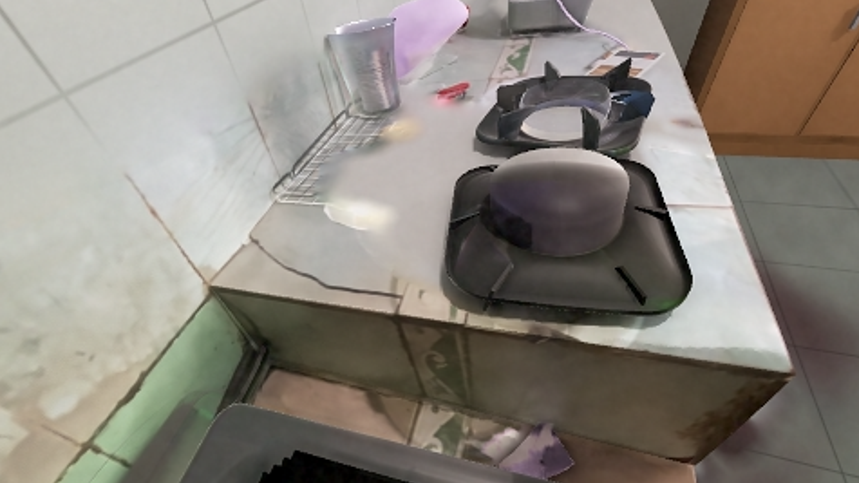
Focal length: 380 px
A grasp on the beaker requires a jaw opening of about 10.2 centimeters.
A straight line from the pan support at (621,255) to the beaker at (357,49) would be 55.9 centimeters long.
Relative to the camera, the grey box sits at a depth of 86.9 centimeters.
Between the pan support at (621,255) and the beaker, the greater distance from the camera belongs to the beaker.
